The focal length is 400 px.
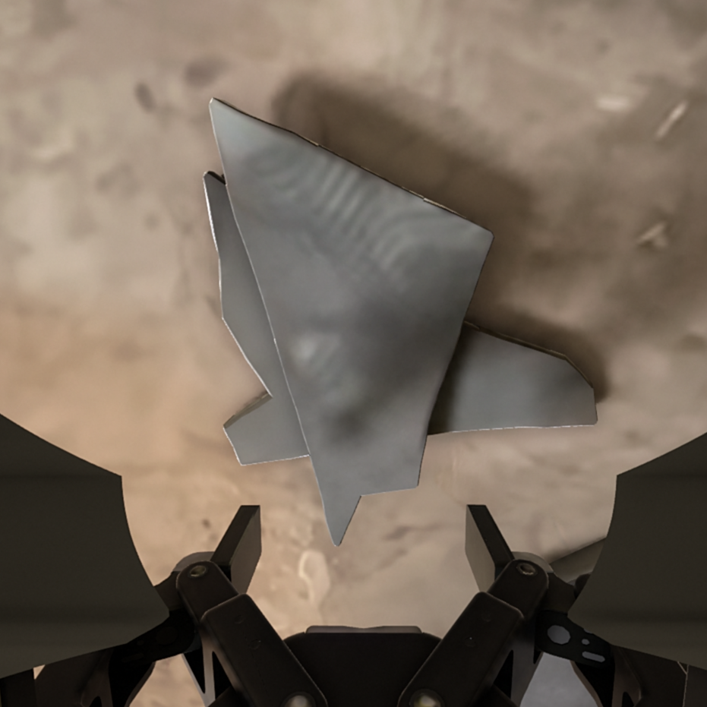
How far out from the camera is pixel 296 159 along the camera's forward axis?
165mm

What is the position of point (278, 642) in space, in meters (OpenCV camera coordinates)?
(-0.017, 0.067, 0.097)

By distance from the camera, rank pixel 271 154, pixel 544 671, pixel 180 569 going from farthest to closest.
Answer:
pixel 544 671
pixel 271 154
pixel 180 569

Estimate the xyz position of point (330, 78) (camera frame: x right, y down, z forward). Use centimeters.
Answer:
(-1.1, -13.3, 19.1)

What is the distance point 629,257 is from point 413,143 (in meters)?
0.130

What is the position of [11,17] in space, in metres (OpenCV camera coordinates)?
(-0.159, -0.156, 0.187)

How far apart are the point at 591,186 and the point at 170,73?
216 mm

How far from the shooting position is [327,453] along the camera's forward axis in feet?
0.671

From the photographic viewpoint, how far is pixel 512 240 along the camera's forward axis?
0.211 metres

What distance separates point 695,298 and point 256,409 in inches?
9.77

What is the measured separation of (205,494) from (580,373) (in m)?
0.232

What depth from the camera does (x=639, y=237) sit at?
0.685 ft

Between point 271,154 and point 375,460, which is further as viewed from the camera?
point 375,460

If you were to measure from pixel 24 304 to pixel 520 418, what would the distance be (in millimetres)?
280

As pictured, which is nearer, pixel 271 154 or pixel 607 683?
pixel 607 683

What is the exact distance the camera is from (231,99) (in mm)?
194

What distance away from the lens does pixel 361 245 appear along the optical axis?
0.573 feet

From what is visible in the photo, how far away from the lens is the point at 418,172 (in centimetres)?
20.2

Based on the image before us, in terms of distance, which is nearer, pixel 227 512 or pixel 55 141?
pixel 55 141

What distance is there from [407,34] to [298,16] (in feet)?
0.168

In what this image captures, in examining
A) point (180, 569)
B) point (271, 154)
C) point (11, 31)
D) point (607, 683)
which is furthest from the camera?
point (11, 31)

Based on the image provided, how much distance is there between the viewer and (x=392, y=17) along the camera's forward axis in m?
0.183

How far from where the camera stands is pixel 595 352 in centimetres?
22.8
